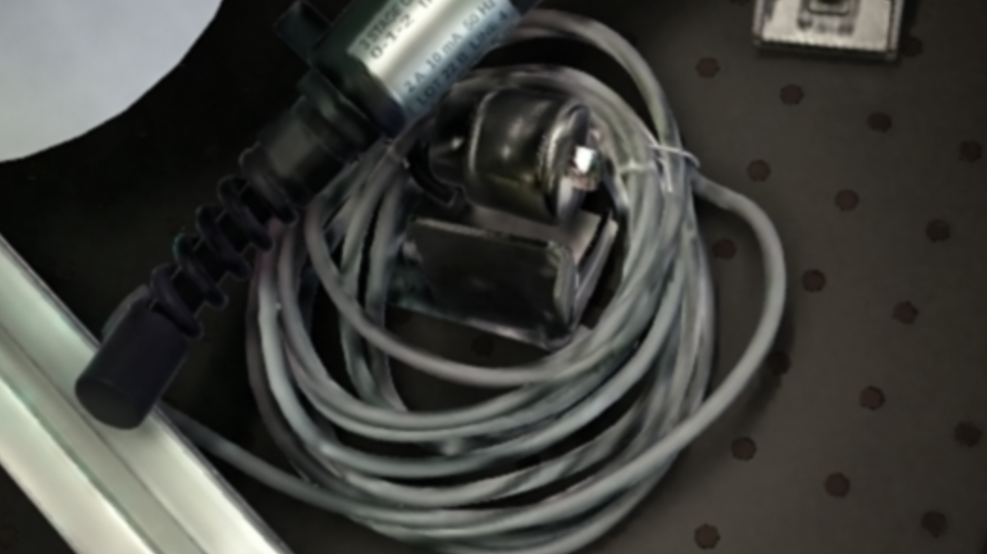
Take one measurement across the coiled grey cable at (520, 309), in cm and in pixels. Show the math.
Physical size ≈ 13.9 cm
Endpoints: (290, 495), (698, 167)
Size in the image = √((698 − 290)² + (495 − 167)²) = 523 px
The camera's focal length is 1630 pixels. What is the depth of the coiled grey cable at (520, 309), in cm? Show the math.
Depth = focal length × physical size ÷ size in the image = 1630 × 13.9 ÷ 523 = 43.3 cm
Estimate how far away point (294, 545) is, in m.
0.442
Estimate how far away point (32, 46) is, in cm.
40.5
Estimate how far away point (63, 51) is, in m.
0.410
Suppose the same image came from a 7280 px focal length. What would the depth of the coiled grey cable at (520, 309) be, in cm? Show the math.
Depth = focal length × physical size ÷ size in the image = 7280 × 13.9 ÷ 523 = 193.5 cm
